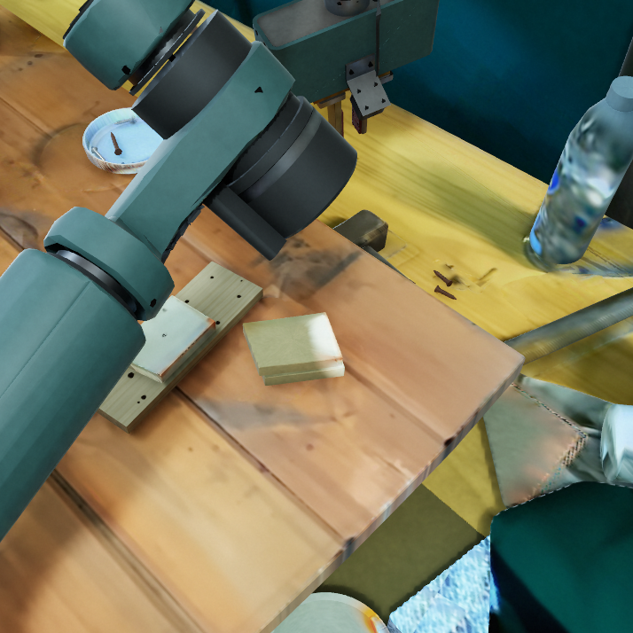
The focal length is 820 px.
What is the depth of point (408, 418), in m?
0.646
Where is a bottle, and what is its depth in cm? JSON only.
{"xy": [554, 226], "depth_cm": 88.5}
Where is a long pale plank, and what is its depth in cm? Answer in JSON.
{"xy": [233, 293], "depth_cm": 72.0}
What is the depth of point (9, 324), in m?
0.319
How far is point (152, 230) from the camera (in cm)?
35.4
